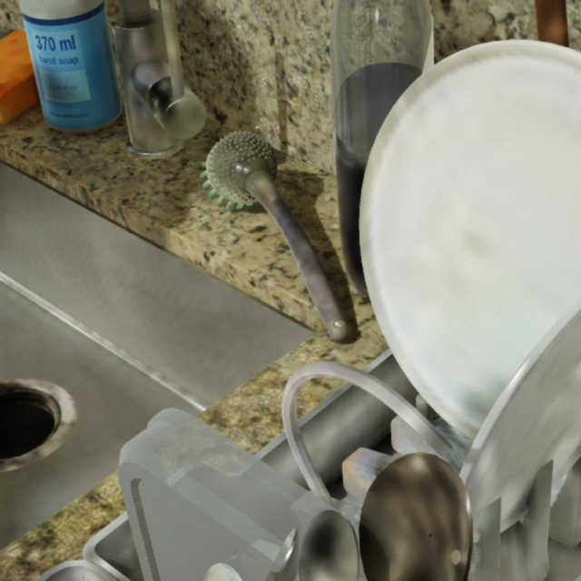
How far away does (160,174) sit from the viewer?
92.9 cm

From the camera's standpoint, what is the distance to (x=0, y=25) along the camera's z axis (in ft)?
3.833

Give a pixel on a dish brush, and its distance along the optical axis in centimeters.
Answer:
(241, 171), 84.0 centimeters

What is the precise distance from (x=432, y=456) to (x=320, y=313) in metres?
0.444

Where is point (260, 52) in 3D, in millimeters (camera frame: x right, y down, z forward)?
(-21, -173, 903)

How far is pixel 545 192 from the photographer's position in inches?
21.78

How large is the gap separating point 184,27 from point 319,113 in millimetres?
145

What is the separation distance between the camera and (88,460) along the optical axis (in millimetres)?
914

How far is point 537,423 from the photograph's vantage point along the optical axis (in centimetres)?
47.8

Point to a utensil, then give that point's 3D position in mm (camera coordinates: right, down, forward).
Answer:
(393,542), at (29, 71, 349)

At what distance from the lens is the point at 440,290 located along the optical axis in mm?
608

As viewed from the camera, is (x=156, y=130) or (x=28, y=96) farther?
(x=28, y=96)

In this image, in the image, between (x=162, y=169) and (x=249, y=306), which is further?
(x=162, y=169)

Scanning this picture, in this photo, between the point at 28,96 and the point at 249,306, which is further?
the point at 28,96

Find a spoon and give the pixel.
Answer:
(328, 556)

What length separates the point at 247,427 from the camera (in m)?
0.698

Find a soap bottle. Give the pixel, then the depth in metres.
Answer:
[84,75], 0.958 metres

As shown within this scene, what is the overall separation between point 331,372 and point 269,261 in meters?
0.437

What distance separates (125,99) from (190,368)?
207 mm

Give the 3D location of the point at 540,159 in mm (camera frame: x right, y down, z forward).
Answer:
(111, -58, 551)

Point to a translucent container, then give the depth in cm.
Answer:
(248, 500), 41.8 cm

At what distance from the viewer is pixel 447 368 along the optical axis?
1.990ft
